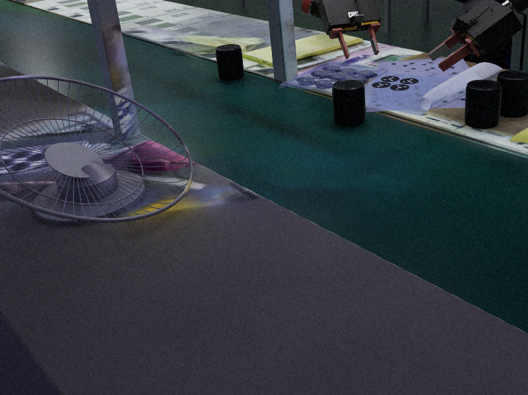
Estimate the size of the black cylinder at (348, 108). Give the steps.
Real size ≈ 10.4 cm
Edges: (348, 80), (348, 126)
Apparent size = 126 - 80 = 46 px
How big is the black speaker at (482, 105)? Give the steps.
Real size ≈ 10.5 cm
Edges: (481, 128), (484, 79)
Apparent size = √((484 - 481)² + (128 - 79)²) = 49 px
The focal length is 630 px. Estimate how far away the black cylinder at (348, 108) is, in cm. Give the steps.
Depth = focal length × real size / apparent size = 630 × 10.4 / 46 = 142.4 cm
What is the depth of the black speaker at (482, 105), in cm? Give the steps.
Depth = focal length × real size / apparent size = 630 × 10.5 / 49 = 135.0 cm
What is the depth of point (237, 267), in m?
0.893
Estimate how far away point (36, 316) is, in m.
0.821
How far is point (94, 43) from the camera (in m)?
2.197
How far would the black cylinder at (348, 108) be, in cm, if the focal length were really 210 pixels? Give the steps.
Depth = focal length × real size / apparent size = 210 × 10.4 / 46 = 47.5 cm
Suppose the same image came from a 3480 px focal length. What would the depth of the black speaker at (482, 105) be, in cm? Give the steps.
Depth = focal length × real size / apparent size = 3480 × 10.5 / 49 = 745.7 cm
